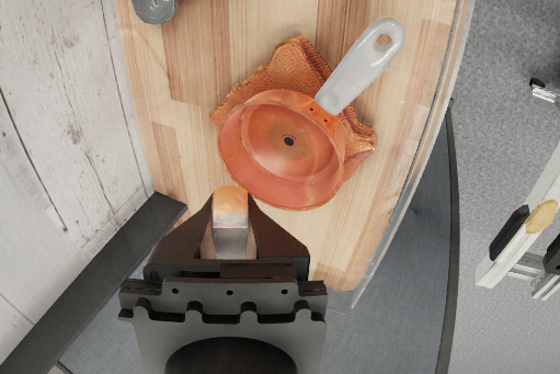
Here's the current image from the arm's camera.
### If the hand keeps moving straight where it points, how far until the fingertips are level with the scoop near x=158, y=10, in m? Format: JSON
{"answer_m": 0.048}

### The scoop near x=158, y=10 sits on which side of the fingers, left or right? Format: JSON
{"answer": "left"}

